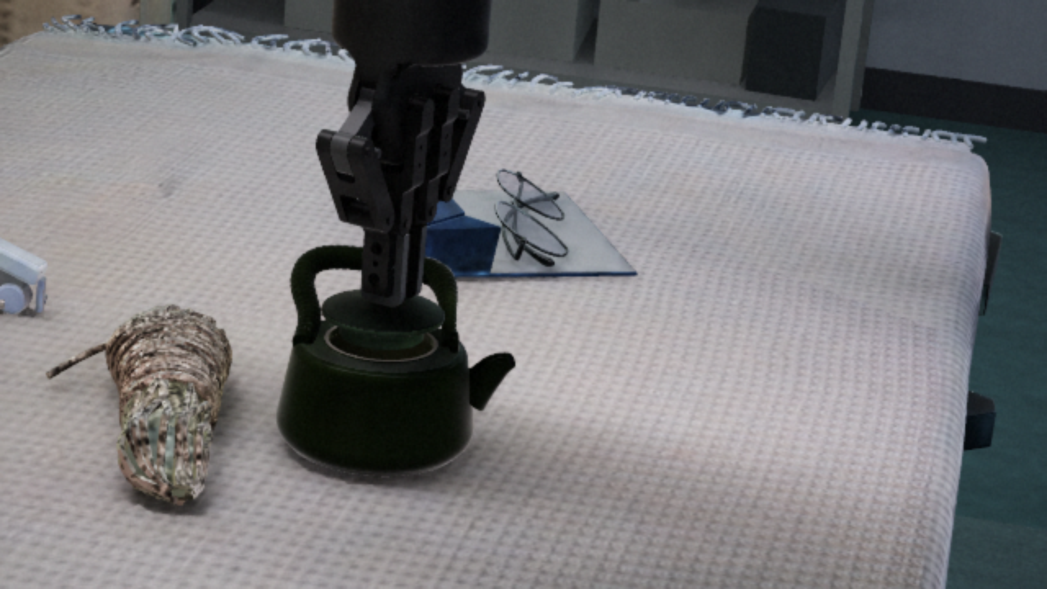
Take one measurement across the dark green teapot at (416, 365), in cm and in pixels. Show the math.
True span ≈ 10.9 cm
Edge pixels: (289, 353), (507, 375)
Span in pixels = √((507 - 289)² + (375 - 353)²) = 219 px
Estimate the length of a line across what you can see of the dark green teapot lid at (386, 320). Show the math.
True span ≈ 5.7 cm
Edge pixels: (323, 316), (439, 325)
Span in pixels = √((439 - 323)² + (325 - 316)²) = 116 px
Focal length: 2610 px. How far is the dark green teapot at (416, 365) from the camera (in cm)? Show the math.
Distance = focal length · true span / span in pixels = 2610 · 10.9 / 219 = 129.9 cm
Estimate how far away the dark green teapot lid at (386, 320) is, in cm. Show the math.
Distance = focal length · true span / span in pixels = 2610 · 5.7 / 116 = 128.2 cm
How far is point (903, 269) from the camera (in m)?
1.650
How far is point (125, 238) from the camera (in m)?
1.573
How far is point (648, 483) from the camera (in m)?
1.296
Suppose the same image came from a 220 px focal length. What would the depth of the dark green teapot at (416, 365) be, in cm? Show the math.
Distance = focal length · true span / span in pixels = 220 · 10.9 / 219 = 10.9 cm
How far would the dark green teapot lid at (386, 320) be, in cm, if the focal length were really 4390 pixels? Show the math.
Distance = focal length · true span / span in pixels = 4390 · 5.7 / 116 = 215.7 cm
